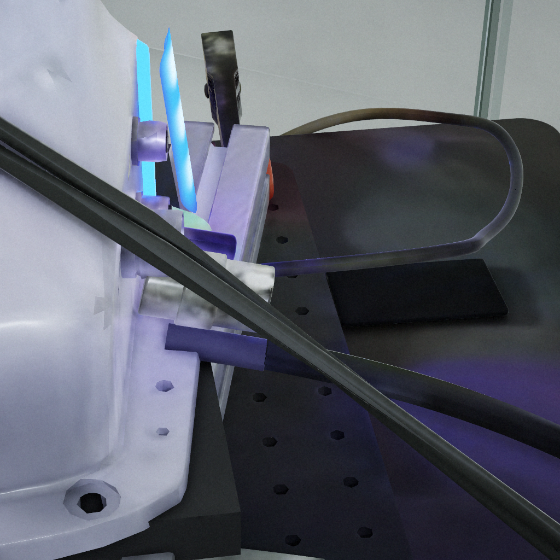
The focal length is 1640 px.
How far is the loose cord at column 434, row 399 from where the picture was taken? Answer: 552 mm.
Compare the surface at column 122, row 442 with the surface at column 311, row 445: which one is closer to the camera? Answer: The surface at column 122, row 442.
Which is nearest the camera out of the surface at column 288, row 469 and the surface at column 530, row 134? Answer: The surface at column 288, row 469.
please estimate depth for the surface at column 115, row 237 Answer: 468 mm.
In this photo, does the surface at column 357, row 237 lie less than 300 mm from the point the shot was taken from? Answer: Nope.
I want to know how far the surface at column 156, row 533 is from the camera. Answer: 493 mm.
